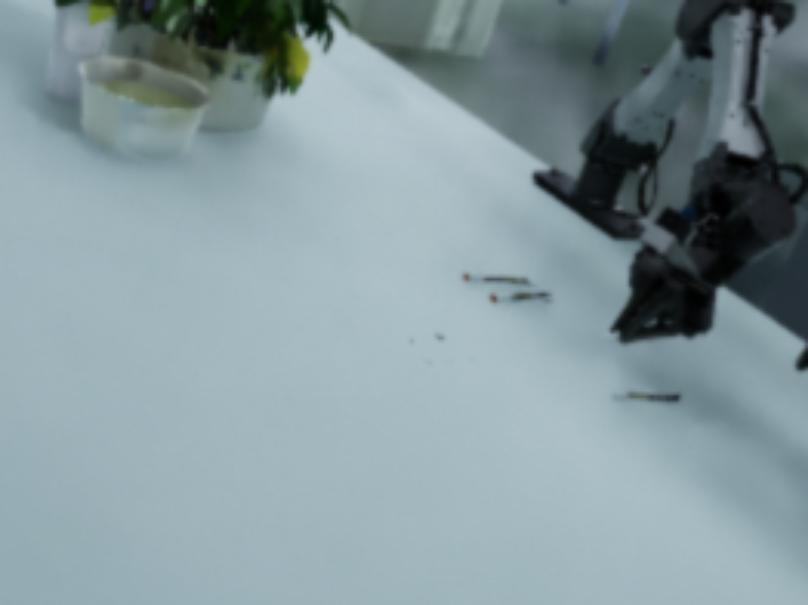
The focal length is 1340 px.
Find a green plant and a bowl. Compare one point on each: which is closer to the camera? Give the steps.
Green plant: at (202, 41), depth ≈ 178.6 cm
Bowl: at (137, 140), depth ≈ 160.6 cm
Compare the depths: 160.6 < 178.6
Closer: bowl
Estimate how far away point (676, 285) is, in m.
1.437
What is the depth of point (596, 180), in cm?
190.1
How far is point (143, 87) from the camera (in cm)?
169.3
